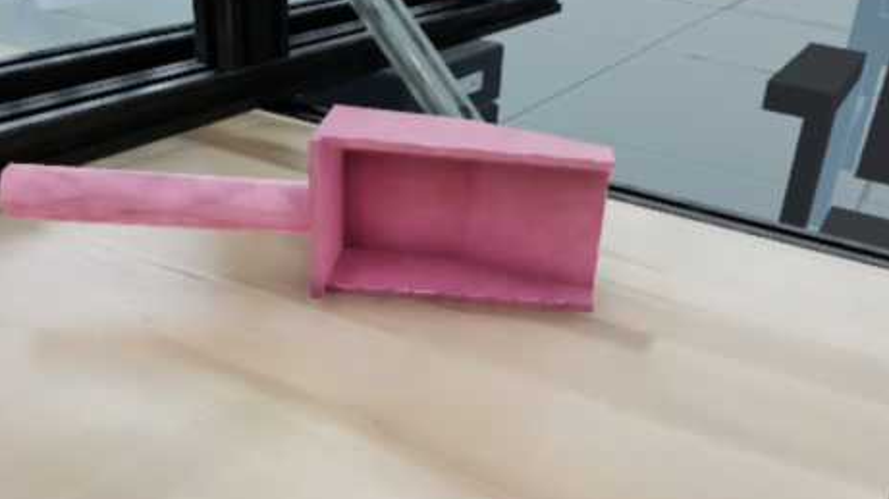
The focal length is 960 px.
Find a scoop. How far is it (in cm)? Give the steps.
Location: (519, 218)
Opposite edges: (6, 166), (601, 231)
Apparent size = sqrt((601 - 6)^2 + (231 - 166)^2) = 599 px
Real size: about 16.6 cm
Depth = focal length * real size / apparent size = 960 * 16.6 / 599 = 26.6 cm
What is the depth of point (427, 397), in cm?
24.1
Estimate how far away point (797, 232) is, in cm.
36.9
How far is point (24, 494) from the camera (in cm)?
19.4
